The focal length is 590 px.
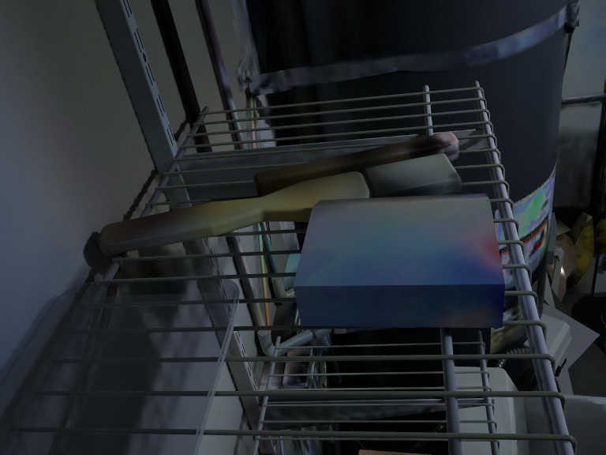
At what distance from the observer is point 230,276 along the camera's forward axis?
422 mm

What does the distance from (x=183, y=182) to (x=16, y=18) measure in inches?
9.34

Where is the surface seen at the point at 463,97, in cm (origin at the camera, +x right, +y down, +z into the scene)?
(24.6, -19.9, 90.9)

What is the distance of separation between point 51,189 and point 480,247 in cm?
30.1

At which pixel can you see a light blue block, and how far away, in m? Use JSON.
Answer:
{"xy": [398, 244], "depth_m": 0.367}

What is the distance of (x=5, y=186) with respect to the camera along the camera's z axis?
1.258 ft

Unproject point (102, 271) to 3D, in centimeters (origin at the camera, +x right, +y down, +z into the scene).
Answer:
(-16.6, 3.6, 49.2)

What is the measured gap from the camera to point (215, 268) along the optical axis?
27.06 inches

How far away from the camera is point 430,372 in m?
0.794

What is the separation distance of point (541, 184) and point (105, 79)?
2.698 ft

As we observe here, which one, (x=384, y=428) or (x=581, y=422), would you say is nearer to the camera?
(x=581, y=422)

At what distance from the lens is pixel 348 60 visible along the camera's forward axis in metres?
0.897

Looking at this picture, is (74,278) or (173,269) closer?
(74,278)

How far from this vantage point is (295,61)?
1.381 m

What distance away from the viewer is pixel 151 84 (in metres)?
0.550

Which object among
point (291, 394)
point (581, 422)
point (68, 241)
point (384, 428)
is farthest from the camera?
point (384, 428)

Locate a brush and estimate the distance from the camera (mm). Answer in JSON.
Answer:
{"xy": [167, 232], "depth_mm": 456}

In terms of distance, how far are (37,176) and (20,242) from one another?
2.00 inches

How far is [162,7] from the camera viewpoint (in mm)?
621
